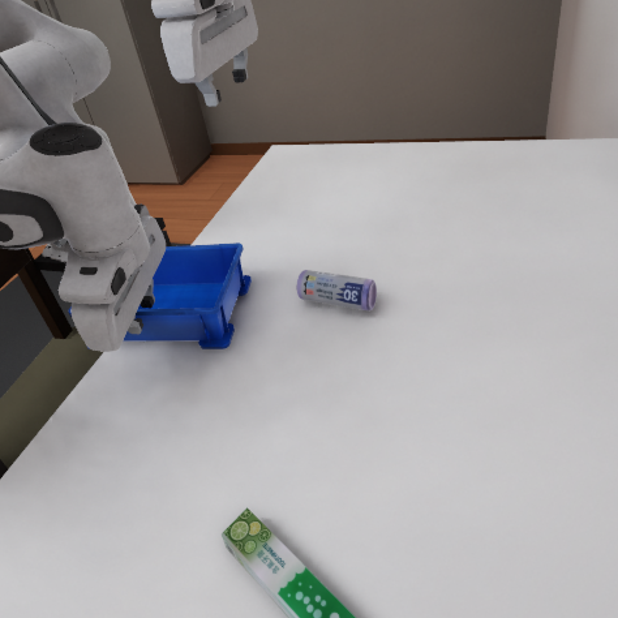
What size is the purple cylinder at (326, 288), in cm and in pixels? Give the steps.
Actual span ≈ 11.8 cm
Opposite edges: (297, 284), (376, 295)
Apparent span = √((376 − 297)² + (295 − 284)²) = 80 px
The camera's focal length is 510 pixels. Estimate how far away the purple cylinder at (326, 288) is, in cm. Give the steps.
Depth = focal length × actual span ÷ apparent span = 510 × 11.8 ÷ 80 = 75.2 cm
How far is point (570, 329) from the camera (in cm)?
65.6
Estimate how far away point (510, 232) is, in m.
0.846
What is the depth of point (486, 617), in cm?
42.2
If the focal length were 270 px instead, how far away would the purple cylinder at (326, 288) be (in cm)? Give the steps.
Depth = focal length × actual span ÷ apparent span = 270 × 11.8 ÷ 80 = 39.8 cm
